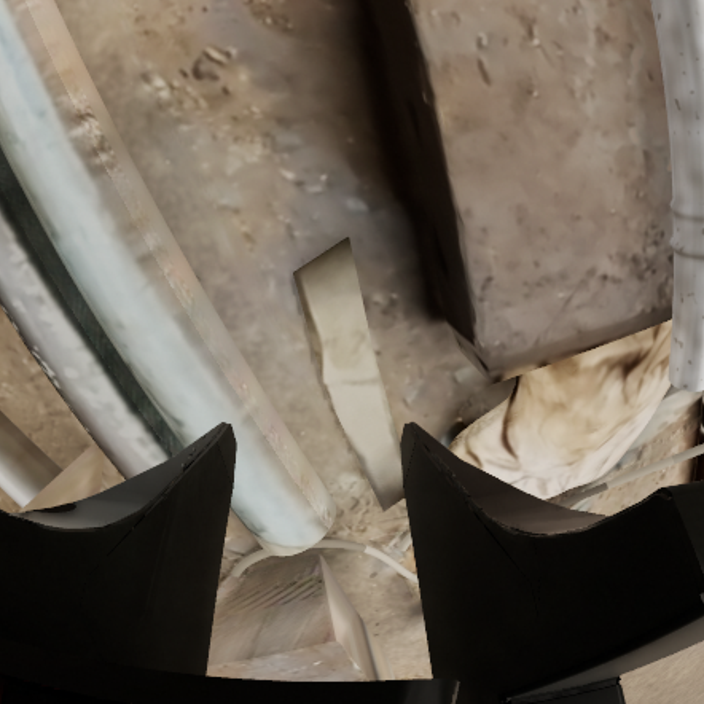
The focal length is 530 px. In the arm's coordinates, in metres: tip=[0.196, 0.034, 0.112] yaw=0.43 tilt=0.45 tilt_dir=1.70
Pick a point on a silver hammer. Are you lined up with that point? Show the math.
Silver hammer: pixel (698, 244)
Spot straight below the gripper: (288, 295)
Error right in the picture ~ 0.169 m
Error up in the picture ~ 0.041 m
Picture right, in the arm's axes = (cos(yaw), sin(yaw)) = (cos(0.43), sin(0.43)) = (0.909, 0.417)
Picture up, in the arm's axes = (-sin(yaw), cos(yaw)) = (-0.417, 0.909)
Move = error right * picture right + error up * picture up = 0.169 * (0.909, 0.417) + 0.041 * (-0.417, 0.909) = (0.137, 0.108) m
New position = tip + move = (0.196, 0.034) + (0.137, 0.108) = (0.333, 0.142) m
Distance to move = sqrt(0.137**2 + 0.108**2) = 0.174 m
Lined up (within 0.02 m)? 0.174 >= 0.02, so no
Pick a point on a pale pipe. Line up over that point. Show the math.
Pale pipe: pixel (69, 193)
Spot straight below the gripper: (288, 295)
Error right in the picture ~ -0.086 m
Error up in the picture ~ 0.058 m
Picture right, in the arm's axes = (cos(yaw), sin(yaw)) = (cos(0.43), sin(0.43)) = (0.909, 0.417)
Picture up, in the arm's axes = (-sin(yaw), cos(yaw)) = (-0.417, 0.909)
Move = error right * picture right + error up * picture up = -0.086 * (0.909, 0.417) + 0.058 * (-0.417, 0.909) = (-0.102, 0.017) m
New position = tip + move = (0.196, 0.034) + (-0.102, 0.017) = (0.094, 0.051) m
Distance to move = sqrt((-0.102)**2 + 0.017**2) = 0.103 m
Already lined up (within 0.02 m)? 0.103 >= 0.02, so no
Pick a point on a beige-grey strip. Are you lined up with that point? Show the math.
Beige-grey strip: pixel (328, 274)
Spot straight below the gripper: (288, 295)
Error right in the picture ~ 0.019 m
Error up in the picture ~ 0.010 m
Picture right, in the arm's axes = (cos(yaw), sin(yaw)) = (cos(0.43), sin(0.43)) = (0.909, 0.417)
Picture up, in the arm's axes = (-sin(yaw), cos(yaw)) = (-0.417, 0.909)
Move = error right * picture right + error up * picture up = 0.019 * (0.909, 0.417) + 0.010 * (-0.417, 0.909) = (0.013, 0.017) m
New position = tip + move = (0.196, 0.034) + (0.013, 0.017) = (0.209, 0.051) m
Distance to move = sqrt(0.013**2 + 0.017**2) = 0.021 m
Lined up (within 0.02 m)? 0.021 >= 0.02, so no
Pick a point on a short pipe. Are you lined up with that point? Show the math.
Short pipe: pixel (34, 492)
Spot straight below the gripper: (288, 295)
Error right in the picture ~ -0.132 m
Error up in the picture ~ -0.078 m
Picture right, in the arm's axes = (cos(yaw), sin(yaw)) = (cos(0.43), sin(0.43)) = (0.909, 0.417)
Picture up, in the arm's axes = (-sin(yaw), cos(yaw)) = (-0.417, 0.909)
Move = error right * picture right + error up * picture up = -0.132 * (0.909, 0.417) + (-0.078) * (-0.417, 0.909) = (-0.087, -0.126) m
New position = tip + move = (0.196, 0.034) + (-0.087, -0.126) = (0.109, -0.092) m
Distance to move = sqrt((-0.087)**2 + (-0.126)**2) = 0.153 m
Lined up (within 0.02 m)? 0.153 >= 0.02, so no
